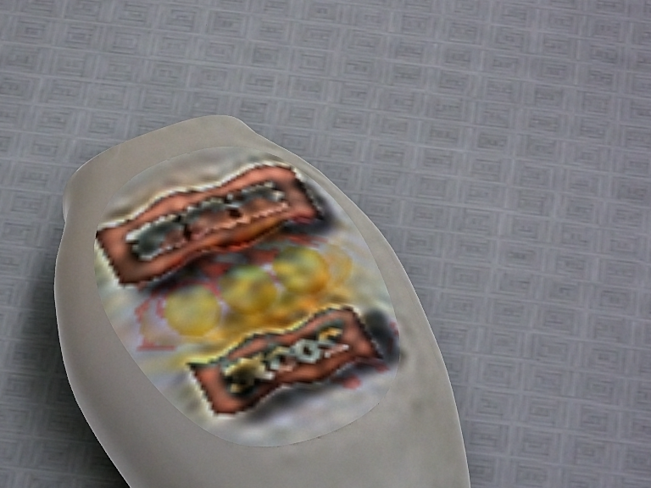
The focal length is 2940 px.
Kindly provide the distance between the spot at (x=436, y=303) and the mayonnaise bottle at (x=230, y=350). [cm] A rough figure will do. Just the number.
7

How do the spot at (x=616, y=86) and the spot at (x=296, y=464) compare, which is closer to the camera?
spot at (x=296, y=464)

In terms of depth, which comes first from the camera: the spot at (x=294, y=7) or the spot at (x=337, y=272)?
spot at (x=337, y=272)

